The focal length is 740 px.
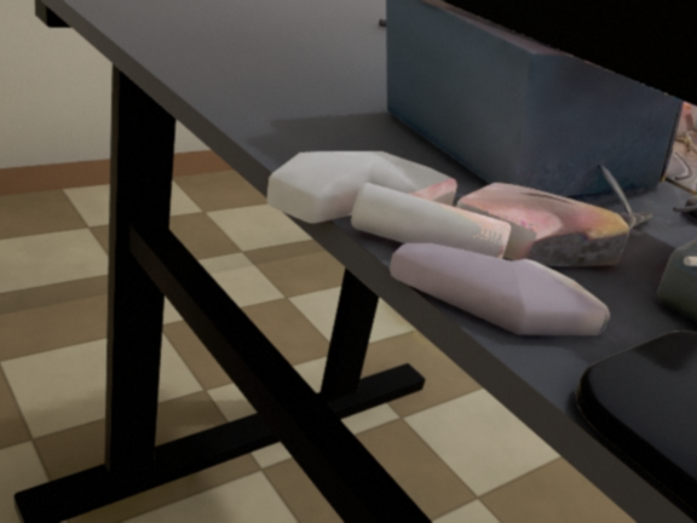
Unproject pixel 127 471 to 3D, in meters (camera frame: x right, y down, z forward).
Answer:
(-0.337, 0.320, 1.141)

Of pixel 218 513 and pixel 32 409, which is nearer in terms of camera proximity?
pixel 218 513

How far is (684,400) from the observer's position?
0.284 metres

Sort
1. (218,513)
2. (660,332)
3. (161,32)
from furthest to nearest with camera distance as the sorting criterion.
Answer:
(218,513) → (161,32) → (660,332)

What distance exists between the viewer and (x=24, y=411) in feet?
4.101

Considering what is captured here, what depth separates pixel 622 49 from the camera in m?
0.277

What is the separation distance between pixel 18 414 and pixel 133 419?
274mm

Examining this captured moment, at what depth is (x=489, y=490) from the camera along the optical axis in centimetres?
127.5

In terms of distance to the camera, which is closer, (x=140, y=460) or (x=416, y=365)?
(x=140, y=460)

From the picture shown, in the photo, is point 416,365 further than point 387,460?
Yes

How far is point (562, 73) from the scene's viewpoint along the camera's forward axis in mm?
411

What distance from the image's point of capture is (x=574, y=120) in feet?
1.432

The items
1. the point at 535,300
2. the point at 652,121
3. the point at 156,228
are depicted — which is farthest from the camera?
the point at 156,228

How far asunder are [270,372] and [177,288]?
0.587ft

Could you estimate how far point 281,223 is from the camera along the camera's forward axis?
198.5 centimetres

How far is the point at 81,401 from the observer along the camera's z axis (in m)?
1.292

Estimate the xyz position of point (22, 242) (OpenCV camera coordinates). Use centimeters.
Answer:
(-73.2, -4.2, 168.6)

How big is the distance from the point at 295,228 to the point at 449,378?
0.655 meters

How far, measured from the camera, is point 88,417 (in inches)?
49.72

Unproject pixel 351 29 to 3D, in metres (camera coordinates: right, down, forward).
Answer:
(0.003, -0.238, 0.765)

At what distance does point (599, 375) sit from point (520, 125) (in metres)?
0.178

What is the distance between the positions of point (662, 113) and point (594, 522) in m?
0.972

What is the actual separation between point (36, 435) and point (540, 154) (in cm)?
104.5
